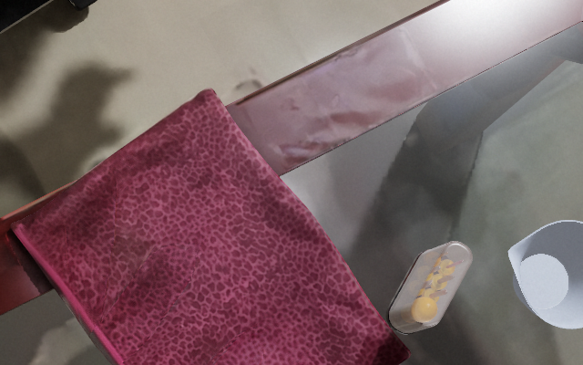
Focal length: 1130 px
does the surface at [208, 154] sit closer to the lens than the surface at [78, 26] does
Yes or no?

yes

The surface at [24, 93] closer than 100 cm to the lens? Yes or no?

no

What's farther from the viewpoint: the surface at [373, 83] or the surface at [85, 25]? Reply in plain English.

The surface at [85, 25] is the more distant one.

